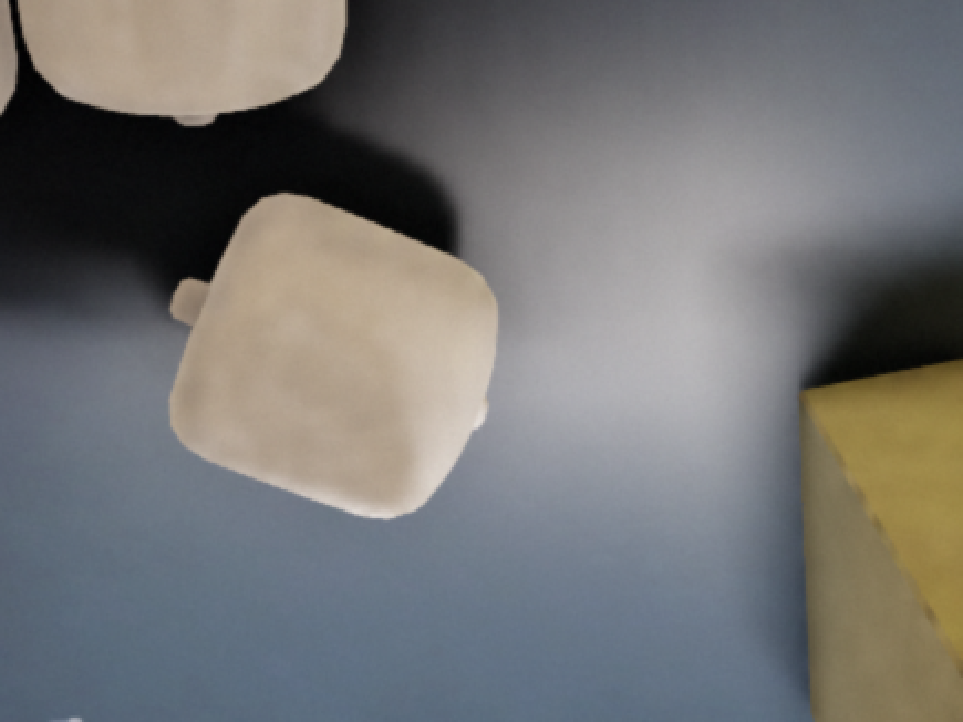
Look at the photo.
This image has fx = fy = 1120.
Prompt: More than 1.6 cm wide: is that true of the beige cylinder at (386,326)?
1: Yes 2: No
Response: 1

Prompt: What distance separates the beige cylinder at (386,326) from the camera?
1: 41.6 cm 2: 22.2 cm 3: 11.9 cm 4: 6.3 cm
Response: 3

